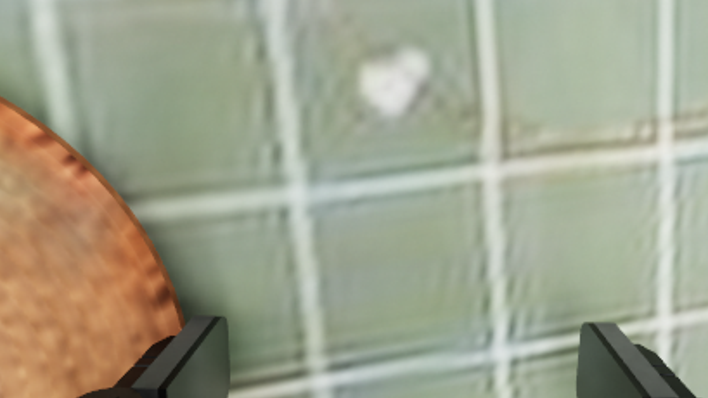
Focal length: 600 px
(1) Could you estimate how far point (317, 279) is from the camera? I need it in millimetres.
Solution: The camera sees point (317, 279) at a depth of 150 millimetres.
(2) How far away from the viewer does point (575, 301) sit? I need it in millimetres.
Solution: The z-distance from the camera to point (575, 301) is 160 millimetres.
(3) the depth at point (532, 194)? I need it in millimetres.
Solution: The camera is separated from point (532, 194) by 152 millimetres.
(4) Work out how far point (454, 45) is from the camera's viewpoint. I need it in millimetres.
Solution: In camera coordinates, point (454, 45) has a depth of 142 millimetres.
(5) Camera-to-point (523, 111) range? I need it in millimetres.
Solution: Point (523, 111) lies at roughly 148 millimetres from the camera.
